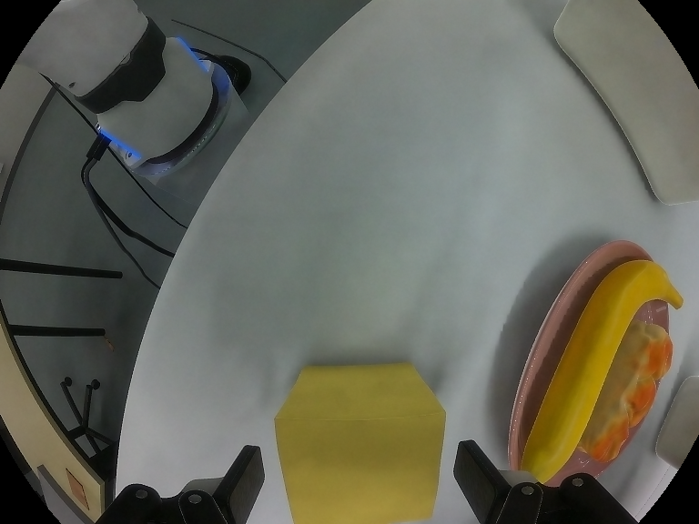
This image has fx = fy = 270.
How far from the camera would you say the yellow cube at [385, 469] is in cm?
roughly 7.6 centimeters

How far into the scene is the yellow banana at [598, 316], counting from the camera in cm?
roughly 11.0 centimeters

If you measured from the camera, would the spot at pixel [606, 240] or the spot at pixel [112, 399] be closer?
the spot at pixel [606, 240]

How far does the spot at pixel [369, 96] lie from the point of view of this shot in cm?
roughly 15.0 centimeters

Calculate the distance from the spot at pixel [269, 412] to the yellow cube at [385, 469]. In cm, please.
roughly 8.7 centimeters

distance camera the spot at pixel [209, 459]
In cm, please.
roughly 13.4 centimeters

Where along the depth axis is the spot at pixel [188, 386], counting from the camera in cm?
roughly 13.9 centimeters

